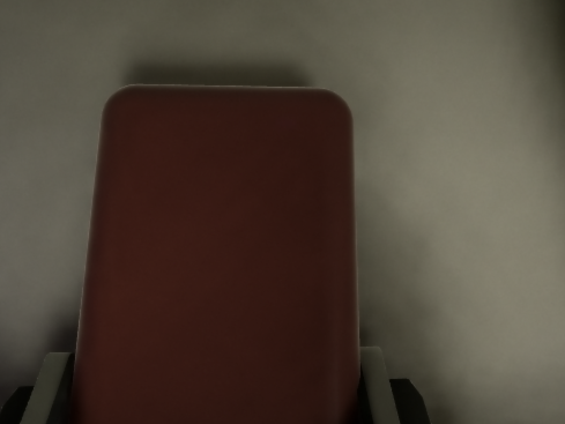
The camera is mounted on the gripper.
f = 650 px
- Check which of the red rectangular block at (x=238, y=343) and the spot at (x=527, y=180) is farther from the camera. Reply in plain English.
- Seen from the camera, of the red rectangular block at (x=238, y=343) and the spot at (x=527, y=180) the further one is the spot at (x=527, y=180).
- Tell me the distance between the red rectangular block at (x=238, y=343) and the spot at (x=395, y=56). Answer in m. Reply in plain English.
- The real-world distance between the red rectangular block at (x=238, y=343) and the spot at (x=395, y=56) is approximately 0.112 m.
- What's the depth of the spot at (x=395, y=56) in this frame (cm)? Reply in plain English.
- In this image, the depth of the spot at (x=395, y=56) is roughly 19.6 cm.
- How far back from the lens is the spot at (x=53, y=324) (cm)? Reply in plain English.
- The camera sees the spot at (x=53, y=324) at a depth of 16.6 cm.
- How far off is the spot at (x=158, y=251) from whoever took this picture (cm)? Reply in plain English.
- The estimated depth of the spot at (x=158, y=251) from the camera is 12.5 cm.
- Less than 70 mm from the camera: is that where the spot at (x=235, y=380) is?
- Nope
